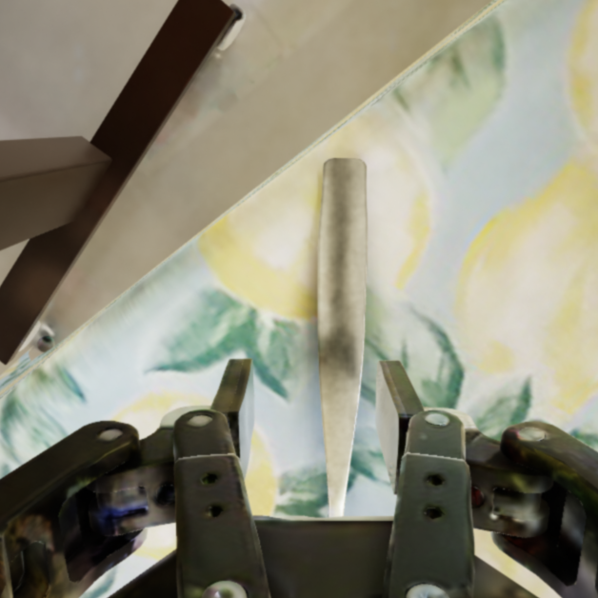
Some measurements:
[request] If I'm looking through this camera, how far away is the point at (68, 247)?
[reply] 872 mm.
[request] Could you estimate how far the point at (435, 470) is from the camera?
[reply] 99 mm.
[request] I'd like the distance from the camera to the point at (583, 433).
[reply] 210 mm.
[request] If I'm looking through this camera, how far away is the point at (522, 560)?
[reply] 118 mm.
